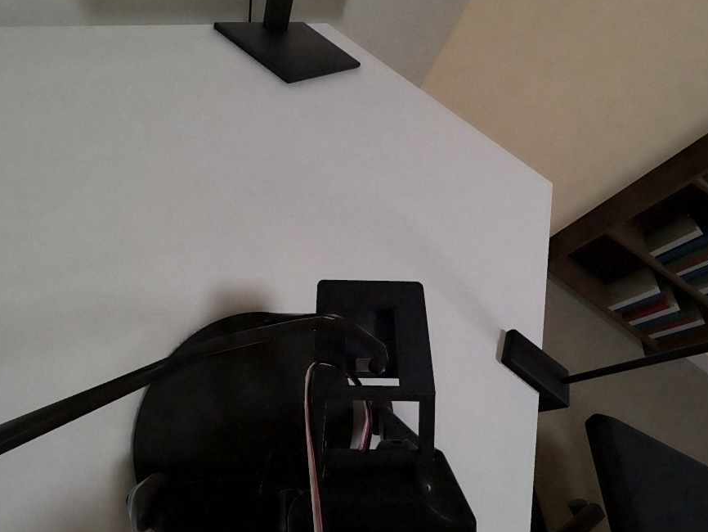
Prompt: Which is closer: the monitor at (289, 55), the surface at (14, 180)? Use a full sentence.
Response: In the depth comparison of the monitor at (289, 55) and the surface at (14, 180), the closer one is the surface at (14, 180).

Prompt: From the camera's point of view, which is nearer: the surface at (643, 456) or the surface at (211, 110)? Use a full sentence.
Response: Weighing the surface at (643, 456) against the surface at (211, 110) for camera distance, the nearer is the surface at (211, 110).

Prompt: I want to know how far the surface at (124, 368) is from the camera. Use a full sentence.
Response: Measured from the camera, the surface at (124, 368) is 15.5 centimetres away.

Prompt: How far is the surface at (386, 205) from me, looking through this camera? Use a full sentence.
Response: The range from the camera to the surface at (386, 205) is 33.2 centimetres.

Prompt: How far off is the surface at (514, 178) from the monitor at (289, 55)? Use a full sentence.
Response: The vector from the monitor at (289, 55) to the surface at (514, 178) has a length of 44.6 centimetres.

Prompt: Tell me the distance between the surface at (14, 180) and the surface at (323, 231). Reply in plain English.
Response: Straight-line distance, the surface at (14, 180) to the surface at (323, 231): 22.3 centimetres.

